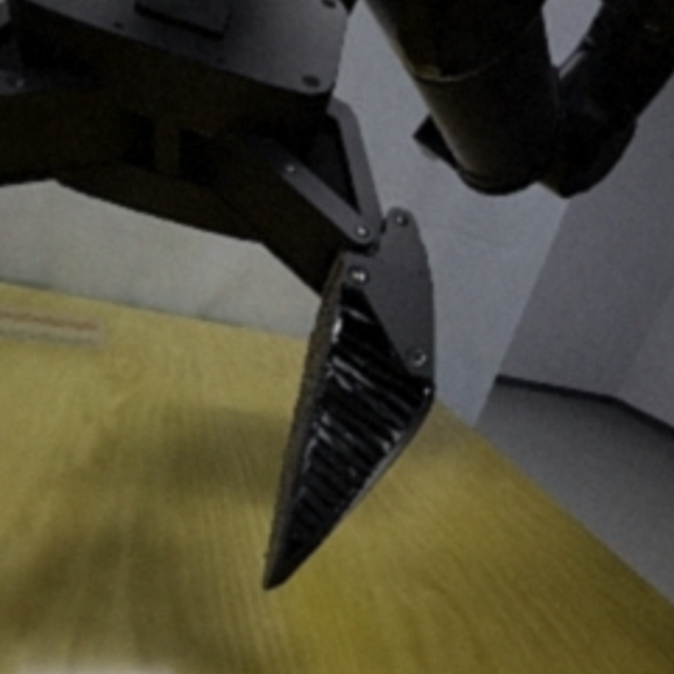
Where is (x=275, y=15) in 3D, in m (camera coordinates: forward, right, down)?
(0.146, -0.017, -0.080)

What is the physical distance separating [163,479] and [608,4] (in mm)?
467

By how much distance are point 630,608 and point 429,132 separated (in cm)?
38.9

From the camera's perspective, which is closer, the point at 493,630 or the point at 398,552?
the point at 493,630

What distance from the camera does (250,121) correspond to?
0.139 meters

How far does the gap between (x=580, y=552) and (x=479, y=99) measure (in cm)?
30.9

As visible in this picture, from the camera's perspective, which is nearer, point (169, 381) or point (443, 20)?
point (443, 20)

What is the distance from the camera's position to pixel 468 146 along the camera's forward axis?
378mm

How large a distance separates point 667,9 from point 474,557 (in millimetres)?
399

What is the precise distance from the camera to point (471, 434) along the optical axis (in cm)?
54.8

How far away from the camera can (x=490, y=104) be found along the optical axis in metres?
0.332

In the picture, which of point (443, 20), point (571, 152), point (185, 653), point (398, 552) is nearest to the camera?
point (185, 653)

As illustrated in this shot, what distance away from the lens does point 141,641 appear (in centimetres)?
18.9

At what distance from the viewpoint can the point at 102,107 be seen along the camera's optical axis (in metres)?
0.139

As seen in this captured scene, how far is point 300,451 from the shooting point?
101mm

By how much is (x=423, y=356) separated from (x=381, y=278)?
0.075 ft

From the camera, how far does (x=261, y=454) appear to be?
37.4 cm

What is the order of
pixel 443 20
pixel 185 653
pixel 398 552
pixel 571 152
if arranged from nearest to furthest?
pixel 185 653
pixel 443 20
pixel 398 552
pixel 571 152

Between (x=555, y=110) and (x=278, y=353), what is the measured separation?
1.248ft

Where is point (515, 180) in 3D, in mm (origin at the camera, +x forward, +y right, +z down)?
(415, 130, -108)

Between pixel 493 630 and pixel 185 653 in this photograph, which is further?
pixel 493 630

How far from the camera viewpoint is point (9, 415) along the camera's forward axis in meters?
0.328

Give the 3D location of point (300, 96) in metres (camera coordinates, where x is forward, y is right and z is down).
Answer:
(0.134, -0.010, -0.055)
